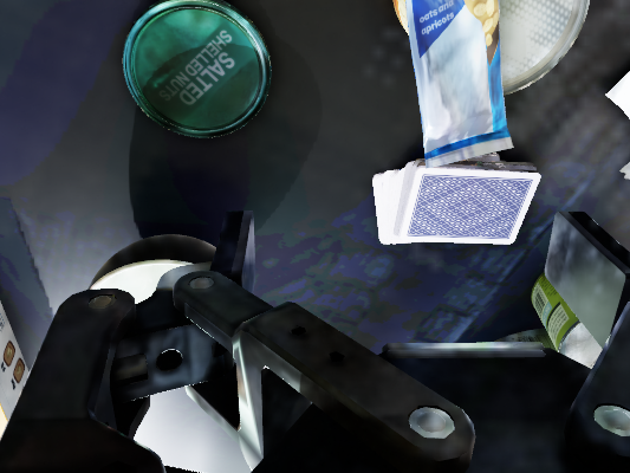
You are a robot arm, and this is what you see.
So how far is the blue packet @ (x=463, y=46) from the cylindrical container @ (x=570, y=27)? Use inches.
around 2.4 in
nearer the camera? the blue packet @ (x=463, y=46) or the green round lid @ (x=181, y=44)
the blue packet
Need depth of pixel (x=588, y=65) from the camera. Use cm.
around 36.2 cm
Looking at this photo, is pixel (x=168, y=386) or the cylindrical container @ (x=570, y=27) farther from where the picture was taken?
the cylindrical container @ (x=570, y=27)
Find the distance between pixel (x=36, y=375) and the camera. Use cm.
around 9.0 cm
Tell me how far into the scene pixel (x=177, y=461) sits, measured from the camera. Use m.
around 0.617 m
